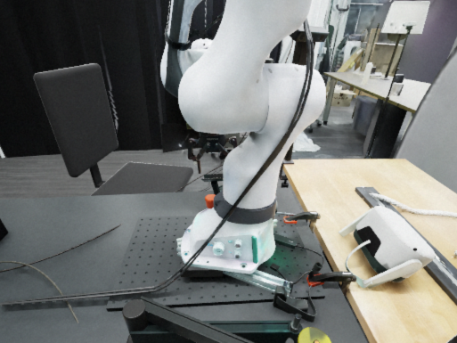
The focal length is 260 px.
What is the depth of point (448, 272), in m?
0.634
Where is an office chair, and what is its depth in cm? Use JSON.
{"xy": [77, 114], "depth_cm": 125.8}
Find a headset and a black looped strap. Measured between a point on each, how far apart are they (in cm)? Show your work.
Headset: at (377, 240), depth ≈ 61.1 cm
Black looped strap: at (291, 307), depth ≈ 51.3 cm
Gap across the image ≈ 25.1 cm
Depth gap = 61.1 − 51.3 = 9.8 cm
Total distance = √(gap across the image² + depth gap²) = √(25.1² + 9.8²) = 26.9 cm
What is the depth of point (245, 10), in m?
0.320
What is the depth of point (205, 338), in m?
0.370
